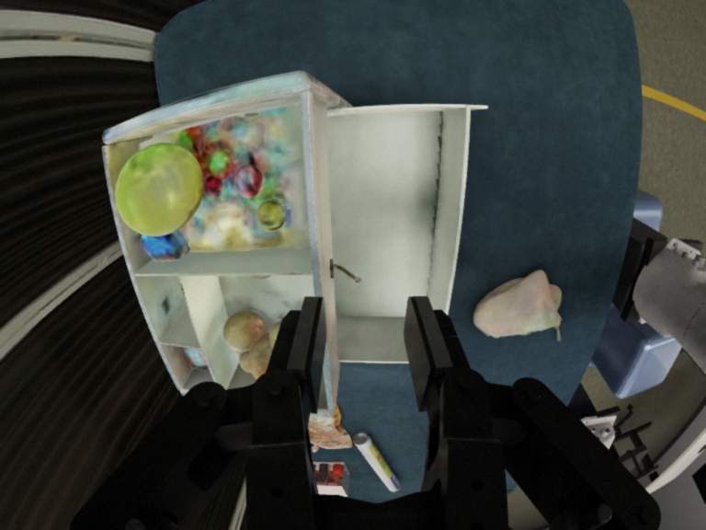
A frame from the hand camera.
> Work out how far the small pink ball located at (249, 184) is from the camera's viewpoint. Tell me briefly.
Maybe 146 mm.
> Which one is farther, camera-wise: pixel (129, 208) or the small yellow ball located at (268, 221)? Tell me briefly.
The small yellow ball located at (268, 221) is more distant.
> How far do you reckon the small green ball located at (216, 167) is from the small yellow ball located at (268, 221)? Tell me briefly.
40 mm or so.
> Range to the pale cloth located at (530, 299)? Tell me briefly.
The pale cloth located at (530, 299) sits about 403 mm away.
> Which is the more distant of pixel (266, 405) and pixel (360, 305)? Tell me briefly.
That's pixel (360, 305).
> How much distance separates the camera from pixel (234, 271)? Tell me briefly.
About 153 mm.
